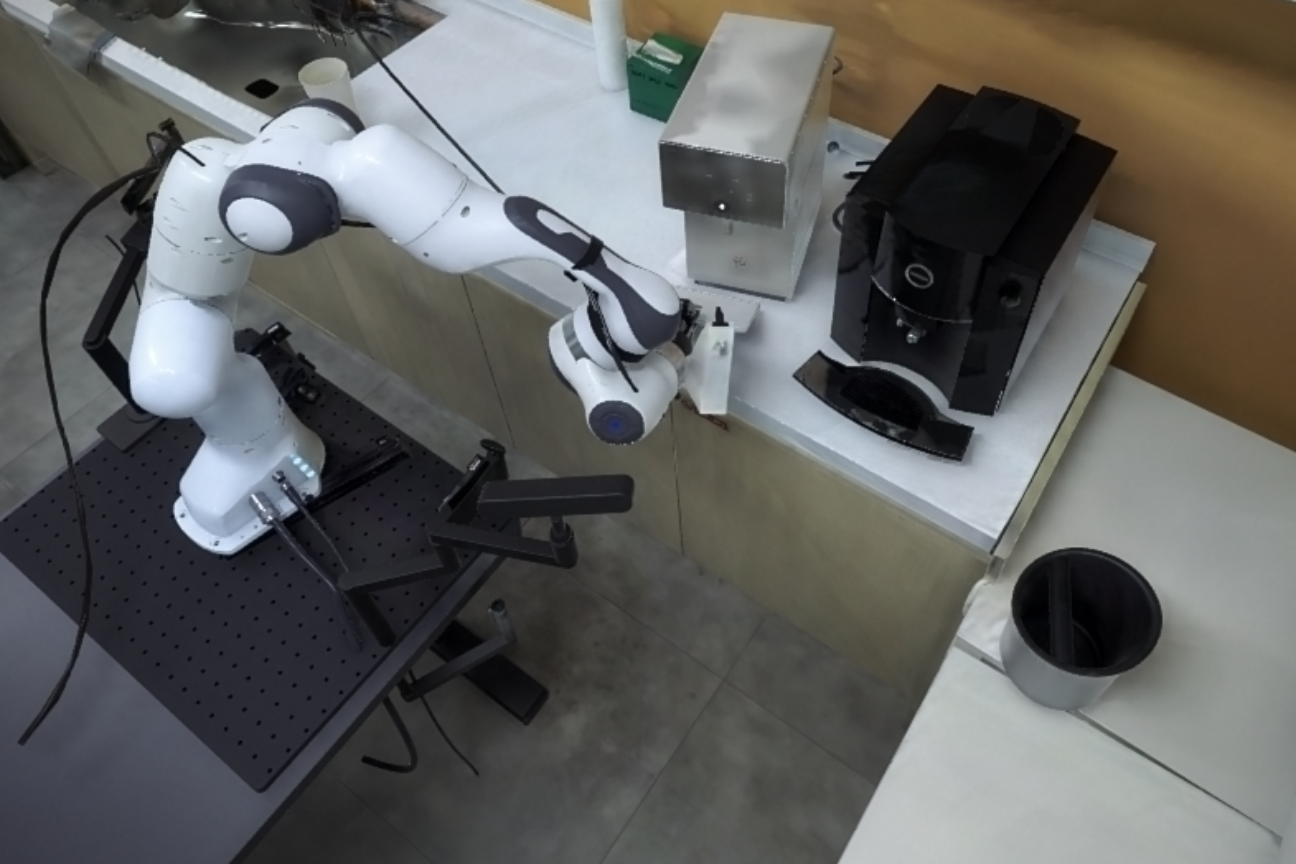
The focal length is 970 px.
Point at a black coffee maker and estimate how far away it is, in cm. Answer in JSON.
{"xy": [1006, 243], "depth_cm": 125.4}
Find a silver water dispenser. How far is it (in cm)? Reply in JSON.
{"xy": [742, 170], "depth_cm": 128.9}
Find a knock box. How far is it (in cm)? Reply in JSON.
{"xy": [1107, 604], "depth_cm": 129.3}
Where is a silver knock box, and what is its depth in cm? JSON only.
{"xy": [1023, 670], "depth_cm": 127.2}
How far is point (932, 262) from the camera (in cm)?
124.5
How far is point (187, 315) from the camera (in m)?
1.207
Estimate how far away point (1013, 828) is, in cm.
120.3
